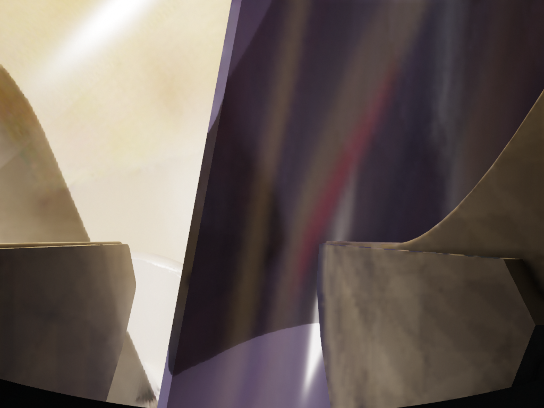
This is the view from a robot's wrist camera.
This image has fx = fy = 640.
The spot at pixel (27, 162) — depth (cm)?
approx. 20cm

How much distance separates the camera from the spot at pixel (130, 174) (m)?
approx. 0.19m

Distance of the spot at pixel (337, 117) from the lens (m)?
approx. 0.15m

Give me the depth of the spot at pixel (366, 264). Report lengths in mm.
approx. 70mm

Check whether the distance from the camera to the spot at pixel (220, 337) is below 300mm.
yes

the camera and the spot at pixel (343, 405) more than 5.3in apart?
no

